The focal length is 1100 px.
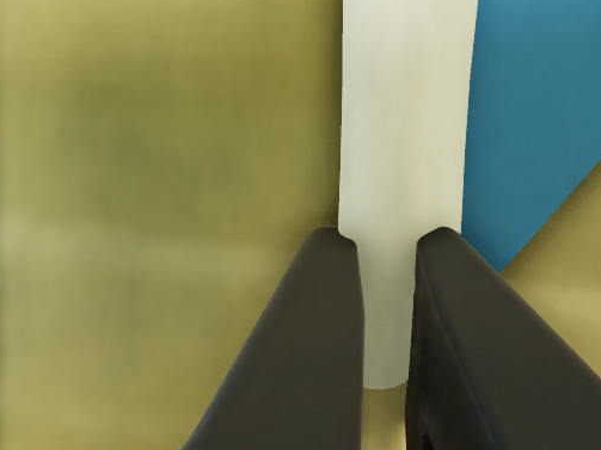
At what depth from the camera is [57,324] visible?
99mm

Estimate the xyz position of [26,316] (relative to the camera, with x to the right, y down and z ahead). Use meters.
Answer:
(-0.024, 0.008, 0.098)

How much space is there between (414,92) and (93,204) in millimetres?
34

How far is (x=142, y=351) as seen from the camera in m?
0.100

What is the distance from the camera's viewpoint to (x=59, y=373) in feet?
0.334

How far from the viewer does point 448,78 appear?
0.071 meters

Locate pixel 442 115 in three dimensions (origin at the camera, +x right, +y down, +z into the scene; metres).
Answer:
(0.009, -0.007, 0.072)

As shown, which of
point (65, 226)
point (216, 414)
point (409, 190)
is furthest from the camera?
point (65, 226)

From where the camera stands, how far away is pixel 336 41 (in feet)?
0.273

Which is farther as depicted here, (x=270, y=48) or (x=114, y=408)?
(x=114, y=408)

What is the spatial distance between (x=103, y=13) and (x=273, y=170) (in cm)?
1.8

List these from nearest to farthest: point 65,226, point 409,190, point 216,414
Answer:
point 216,414 < point 409,190 < point 65,226

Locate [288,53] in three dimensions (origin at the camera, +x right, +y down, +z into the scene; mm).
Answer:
(-1, -13, 84)

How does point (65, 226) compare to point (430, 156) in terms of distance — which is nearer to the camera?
point (430, 156)

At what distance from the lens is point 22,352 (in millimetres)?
101

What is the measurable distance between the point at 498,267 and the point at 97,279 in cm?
3.5

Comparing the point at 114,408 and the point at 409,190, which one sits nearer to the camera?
the point at 409,190

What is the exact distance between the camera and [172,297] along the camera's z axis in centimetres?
9.7

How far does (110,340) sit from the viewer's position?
0.327 feet

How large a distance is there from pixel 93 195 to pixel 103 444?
0.029 meters

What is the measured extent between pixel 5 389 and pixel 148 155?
0.097ft

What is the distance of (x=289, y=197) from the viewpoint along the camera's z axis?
9.1 cm
